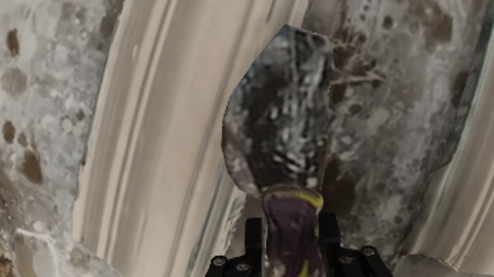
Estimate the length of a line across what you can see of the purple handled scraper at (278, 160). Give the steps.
Actual span ≈ 5.0 cm
Opposite edges: (225, 160), (325, 160)
Apparent span = 325 − 225 = 100 px
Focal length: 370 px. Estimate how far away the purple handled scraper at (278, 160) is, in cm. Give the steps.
Distance from the camera = focal length × actual span / apparent span = 370 × 5.0 / 100 = 18.5 cm
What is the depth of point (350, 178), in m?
0.23
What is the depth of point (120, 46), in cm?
21.3
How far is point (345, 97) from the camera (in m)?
0.22
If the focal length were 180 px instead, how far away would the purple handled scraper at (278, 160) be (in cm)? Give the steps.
Distance from the camera = focal length × actual span / apparent span = 180 × 5.0 / 100 = 9.0 cm
